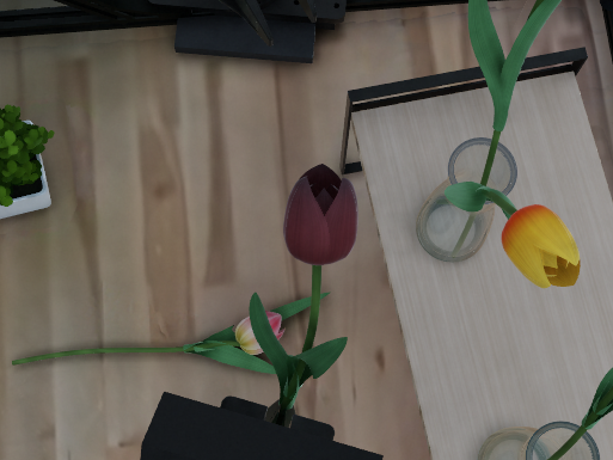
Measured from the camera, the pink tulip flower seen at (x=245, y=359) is 34.1 in away.
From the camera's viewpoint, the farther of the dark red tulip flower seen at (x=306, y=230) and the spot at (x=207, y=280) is the spot at (x=207, y=280).
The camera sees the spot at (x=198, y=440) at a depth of 13.8 in.
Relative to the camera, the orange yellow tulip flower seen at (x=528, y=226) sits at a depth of 18.0 in.
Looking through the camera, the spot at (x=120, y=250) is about 35.6 in away.
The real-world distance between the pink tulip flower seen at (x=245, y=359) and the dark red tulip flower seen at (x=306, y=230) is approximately 18.1 in.
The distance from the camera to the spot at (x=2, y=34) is 37.7 in.
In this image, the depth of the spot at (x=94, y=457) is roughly 33.4 in.
